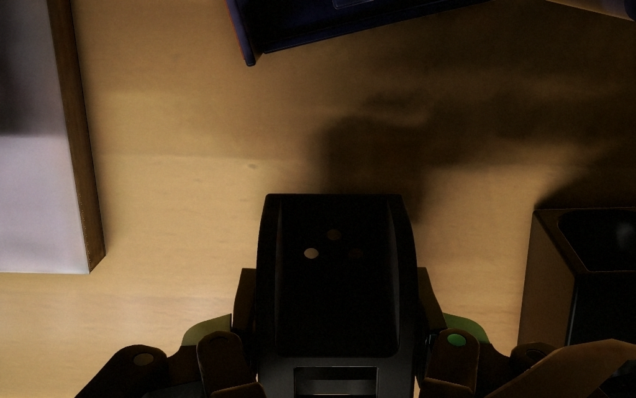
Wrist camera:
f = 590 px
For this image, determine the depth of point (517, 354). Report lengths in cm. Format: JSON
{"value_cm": 14.8}
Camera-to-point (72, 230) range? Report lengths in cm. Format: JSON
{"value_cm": 20.6}
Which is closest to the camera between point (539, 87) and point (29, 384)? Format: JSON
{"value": "point (539, 87)"}
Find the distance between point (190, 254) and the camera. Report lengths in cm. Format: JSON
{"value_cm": 22.7}
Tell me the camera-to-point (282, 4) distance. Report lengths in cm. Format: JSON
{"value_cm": 18.3}
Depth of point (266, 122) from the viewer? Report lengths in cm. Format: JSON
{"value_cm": 20.5}
